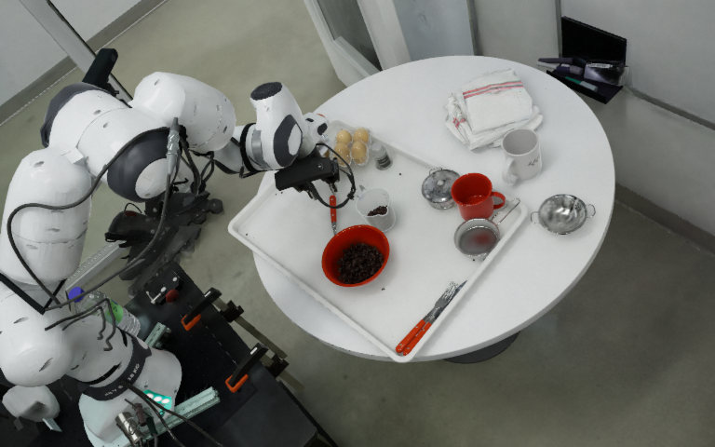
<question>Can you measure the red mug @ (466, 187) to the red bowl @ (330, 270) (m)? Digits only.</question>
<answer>0.37</answer>
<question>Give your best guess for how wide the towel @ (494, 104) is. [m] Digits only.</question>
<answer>0.16</answer>
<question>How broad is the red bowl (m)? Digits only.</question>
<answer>0.16</answer>
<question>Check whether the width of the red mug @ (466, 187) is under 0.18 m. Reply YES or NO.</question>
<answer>YES.</answer>
